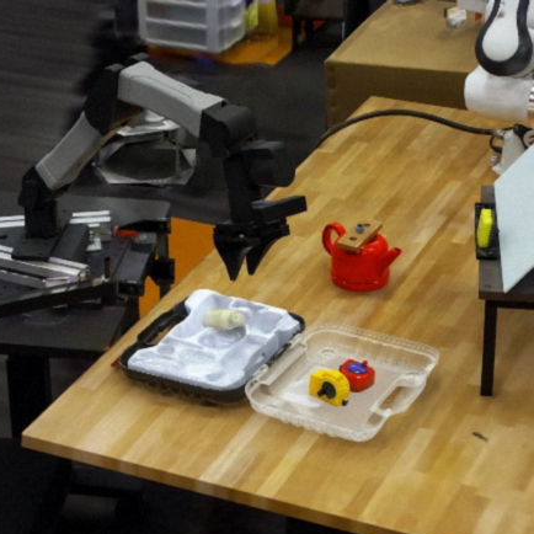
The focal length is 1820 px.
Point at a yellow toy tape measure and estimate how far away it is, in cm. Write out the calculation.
Location: (325, 384)
Endpoints: (308, 386), (349, 389)
Apparent size = sqrt((349 - 308)**2 + (389 - 386)**2) = 41 px
True size ~ 6.9 cm
Depth = focal length * true size / apparent size = 1820 * 6.9 / 41 = 306.3 cm
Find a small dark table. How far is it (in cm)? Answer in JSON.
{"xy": [486, 282], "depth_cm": 286.0}
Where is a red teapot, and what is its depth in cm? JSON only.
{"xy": [348, 263], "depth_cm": 324.2}
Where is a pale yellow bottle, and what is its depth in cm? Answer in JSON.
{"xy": [213, 318], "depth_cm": 306.2}
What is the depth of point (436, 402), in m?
2.923
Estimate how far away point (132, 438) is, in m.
2.862
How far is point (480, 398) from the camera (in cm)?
293.1
